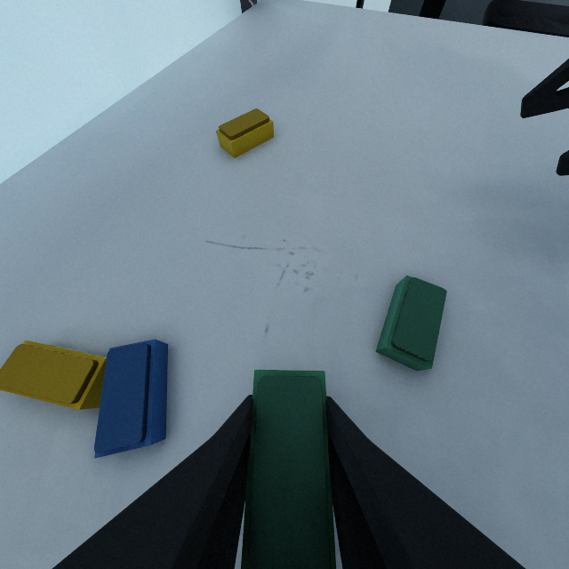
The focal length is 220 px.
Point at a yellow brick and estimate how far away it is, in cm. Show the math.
Position in the image: (253, 132)
Edges: (219, 145), (271, 120)
Size in pixels = √((271 − 219)² + (145 − 120)²) = 58 px
True size ≈ 7.1 cm
Depth = focal length × true size / size in pixels = 220 × 7.1 / 58 = 26.9 cm
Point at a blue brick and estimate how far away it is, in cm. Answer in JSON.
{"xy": [140, 417], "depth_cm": 13.2}
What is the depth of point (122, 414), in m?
0.133
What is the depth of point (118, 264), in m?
0.206
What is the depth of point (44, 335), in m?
0.178
